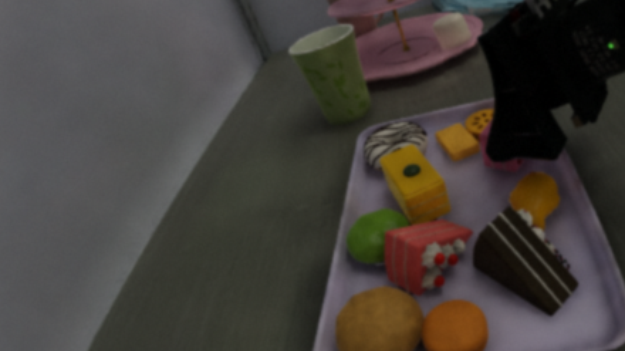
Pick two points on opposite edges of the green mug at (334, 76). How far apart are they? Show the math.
Physical size ≈ 7.0 cm
Endpoints: (311, 88), (360, 63)
Apparent size = √((360 - 311)² + (88 - 63)²) = 55 px
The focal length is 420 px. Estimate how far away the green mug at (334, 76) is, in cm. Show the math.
Depth = focal length · physical size / apparent size = 420 · 7.0 / 55 = 53.5 cm
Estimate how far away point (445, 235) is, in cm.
28.5
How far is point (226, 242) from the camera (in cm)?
41.6
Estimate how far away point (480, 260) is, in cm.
26.3
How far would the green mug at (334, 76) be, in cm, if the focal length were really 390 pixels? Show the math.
Depth = focal length · physical size / apparent size = 390 · 7.0 / 55 = 49.6 cm
